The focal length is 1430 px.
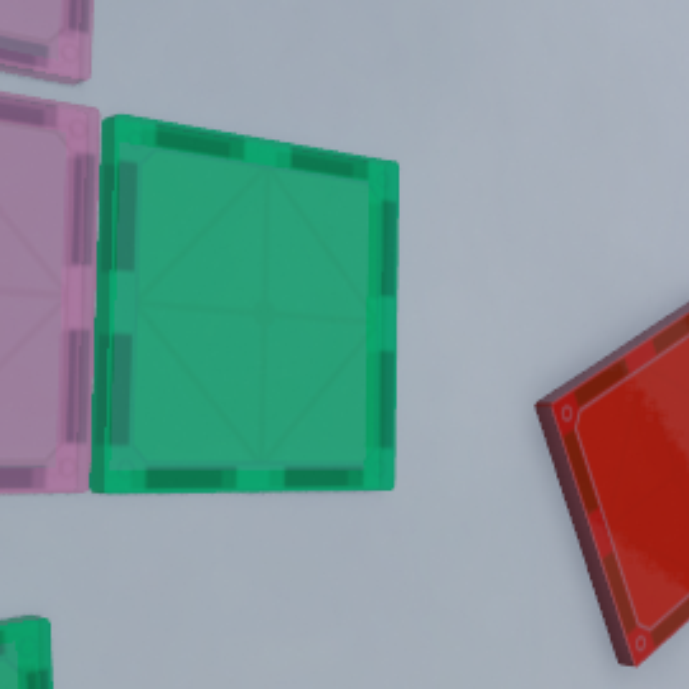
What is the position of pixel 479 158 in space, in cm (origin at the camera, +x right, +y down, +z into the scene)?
(3.3, -4.6, 35.1)

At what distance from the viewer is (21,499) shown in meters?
0.270

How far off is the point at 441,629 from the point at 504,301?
81mm

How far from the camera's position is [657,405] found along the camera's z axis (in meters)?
0.382

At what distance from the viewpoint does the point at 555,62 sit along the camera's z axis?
37.0 centimetres

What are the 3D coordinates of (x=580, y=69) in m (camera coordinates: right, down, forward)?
(0.062, -0.073, 0.376)

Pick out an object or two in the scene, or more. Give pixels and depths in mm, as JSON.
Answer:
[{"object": "green square tile", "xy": [301, 258], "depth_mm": 307}, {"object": "red square tile", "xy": [675, 547], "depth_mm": 384}]

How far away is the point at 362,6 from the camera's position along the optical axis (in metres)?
0.328

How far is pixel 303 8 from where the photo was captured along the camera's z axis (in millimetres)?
317

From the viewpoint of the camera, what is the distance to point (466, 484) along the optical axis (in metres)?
0.344

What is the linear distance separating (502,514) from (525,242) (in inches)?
2.69

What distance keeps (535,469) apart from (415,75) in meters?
0.102

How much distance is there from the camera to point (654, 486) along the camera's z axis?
380 millimetres

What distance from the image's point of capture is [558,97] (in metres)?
0.370
